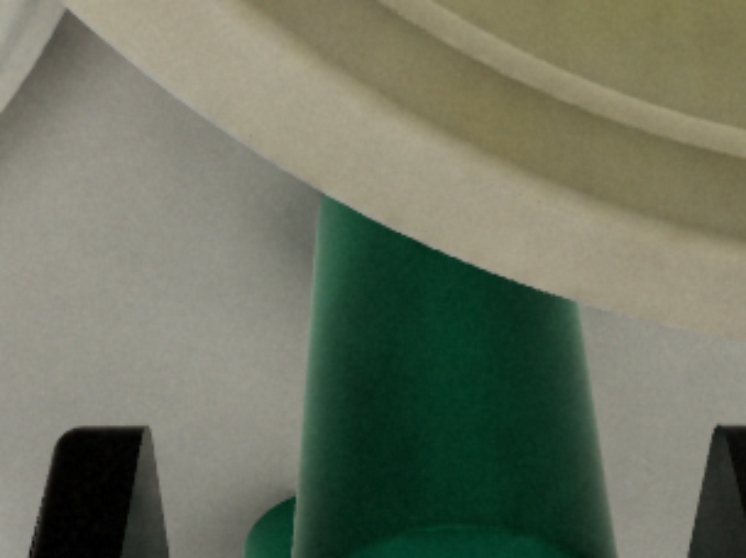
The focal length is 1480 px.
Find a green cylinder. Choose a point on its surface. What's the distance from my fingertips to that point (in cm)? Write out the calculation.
Where the fingertips would meet: pixel (433, 486), depth ≈ 12.5 cm
Green cylinder: pixel (485, 431), depth ≈ 12.3 cm
Ahead = object depth − fingertip depth = 12.3 − 12.5 = -0.2 cm
Right of the fingertips ≈ 0.4 cm
Down from the fingertips ≈ -0.5 cm
Distance = √(ahead² + right² + down²) = √((-0.2)² + 0.4² + (-0.5)²) = 0.7 cm
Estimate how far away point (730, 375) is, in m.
0.18
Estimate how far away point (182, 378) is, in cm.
18.4
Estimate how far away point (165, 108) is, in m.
0.16
